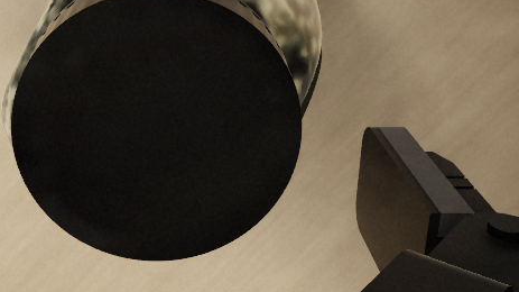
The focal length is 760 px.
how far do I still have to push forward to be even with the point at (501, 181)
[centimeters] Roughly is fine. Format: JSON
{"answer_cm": 10}
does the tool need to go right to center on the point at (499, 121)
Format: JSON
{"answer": true}
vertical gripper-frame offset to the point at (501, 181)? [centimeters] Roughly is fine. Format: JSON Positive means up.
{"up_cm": -6}
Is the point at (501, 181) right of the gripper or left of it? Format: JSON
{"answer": "right"}
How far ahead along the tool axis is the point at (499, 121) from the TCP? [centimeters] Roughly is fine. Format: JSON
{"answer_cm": 10}
